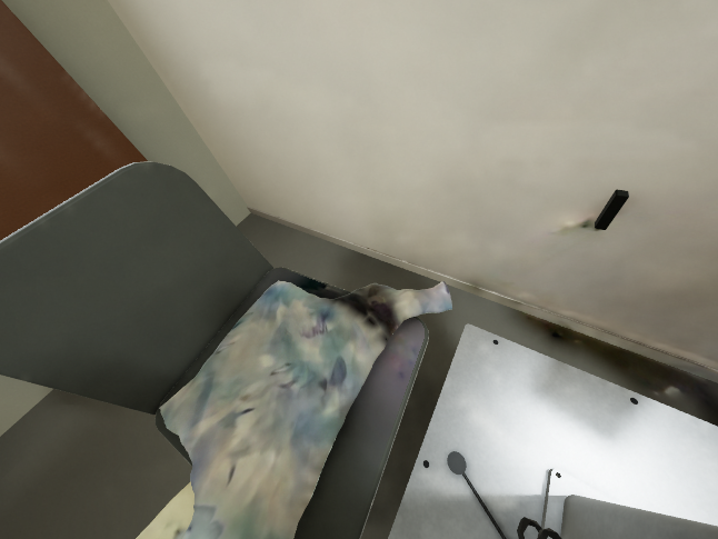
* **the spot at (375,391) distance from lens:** 52.7 cm
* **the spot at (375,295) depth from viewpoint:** 59.2 cm
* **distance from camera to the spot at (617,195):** 48.5 cm
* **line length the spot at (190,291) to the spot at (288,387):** 33.3 cm
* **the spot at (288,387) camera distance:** 51.3 cm
